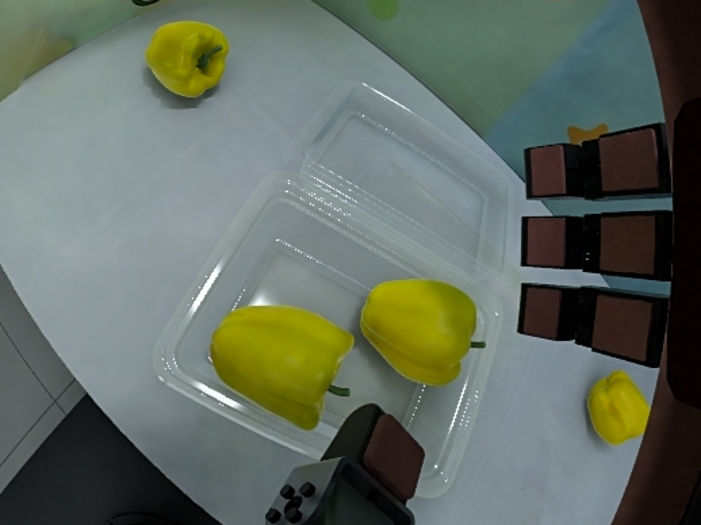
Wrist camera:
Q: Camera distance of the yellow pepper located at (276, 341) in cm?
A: 21.3
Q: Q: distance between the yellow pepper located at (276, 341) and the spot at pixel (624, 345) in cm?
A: 18.1
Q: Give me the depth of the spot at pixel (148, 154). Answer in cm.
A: 29.3
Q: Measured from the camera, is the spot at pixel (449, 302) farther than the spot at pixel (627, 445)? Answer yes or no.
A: no
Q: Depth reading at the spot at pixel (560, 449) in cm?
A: 33.4
